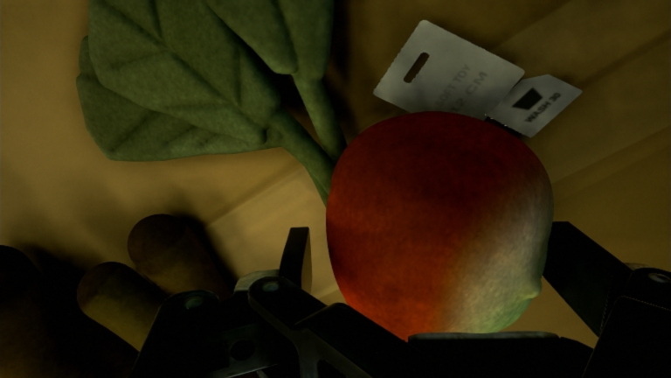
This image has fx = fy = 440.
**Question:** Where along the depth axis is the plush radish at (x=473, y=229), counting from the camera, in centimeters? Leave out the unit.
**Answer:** 13.1

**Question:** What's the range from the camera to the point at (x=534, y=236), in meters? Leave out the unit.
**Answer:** 0.142

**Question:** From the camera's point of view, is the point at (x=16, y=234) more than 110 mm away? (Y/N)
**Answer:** Y

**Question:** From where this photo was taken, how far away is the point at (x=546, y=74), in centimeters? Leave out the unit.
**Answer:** 16.6

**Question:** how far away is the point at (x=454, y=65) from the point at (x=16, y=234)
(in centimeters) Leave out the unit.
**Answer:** 21.7

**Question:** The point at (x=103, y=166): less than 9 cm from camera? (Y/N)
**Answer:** N

